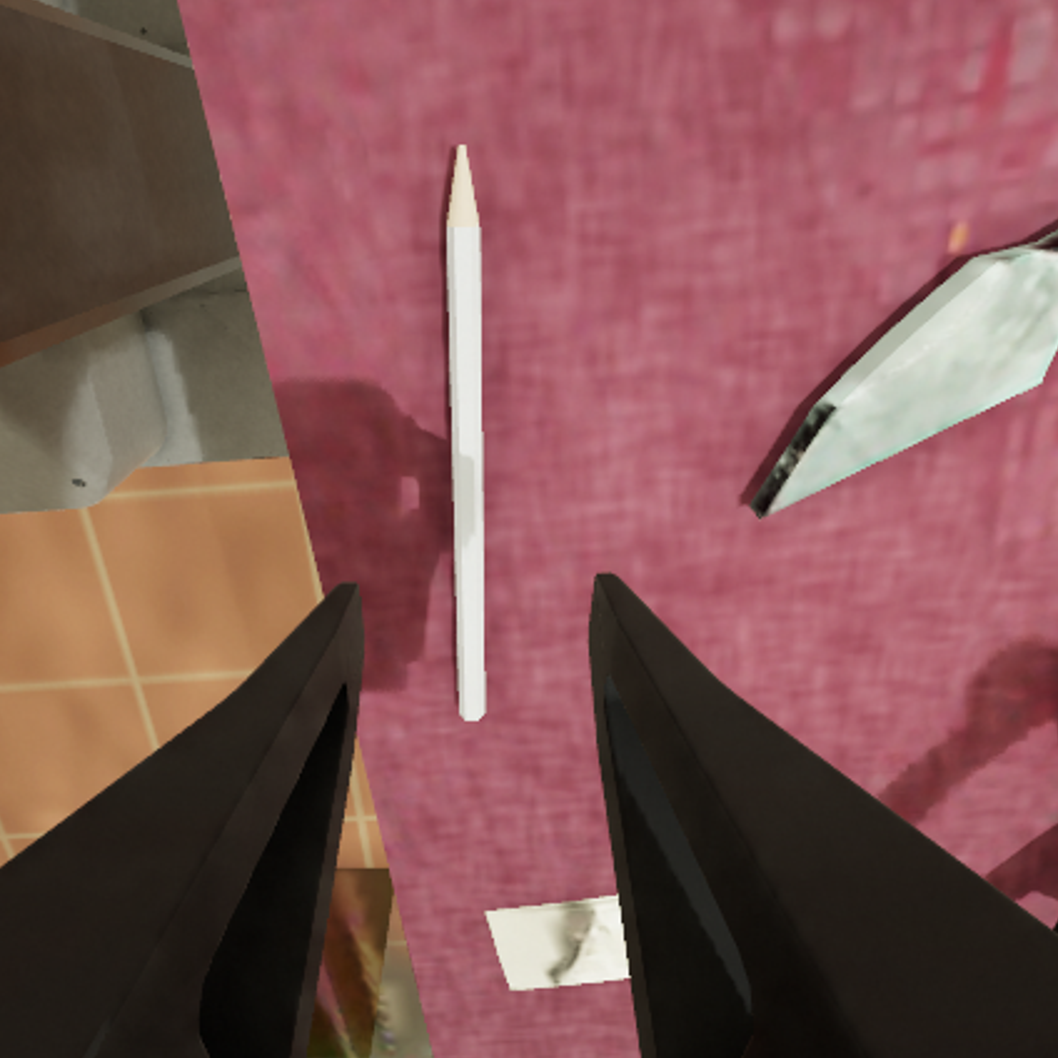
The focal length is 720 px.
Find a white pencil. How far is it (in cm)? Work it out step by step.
Pixel: (470, 465)
Edge pixels: (460, 145), (475, 720)
Size in the image = √((475 − 460)² + (720 − 145)²) = 575 px
Actual size ≈ 12.7 cm
Depth = focal length × actual size ÷ size in the image = 720 × 12.7 ÷ 575 = 15.9 cm
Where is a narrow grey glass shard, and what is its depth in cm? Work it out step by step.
Pixel: (852, 427)
Edge pixels: (946, 279), (1035, 385)
Size in the image = √((1035 − 946)² + (385 − 279)²) = 138 px
Actual size ≈ 2.7 cm
Depth = focal length × actual size ÷ size in the image = 720 × 2.7 ÷ 138 = 14.1 cm
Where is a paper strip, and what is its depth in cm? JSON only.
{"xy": [525, 954], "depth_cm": 20.8}
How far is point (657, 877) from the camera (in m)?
0.086
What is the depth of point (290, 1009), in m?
0.081
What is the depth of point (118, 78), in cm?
31.3
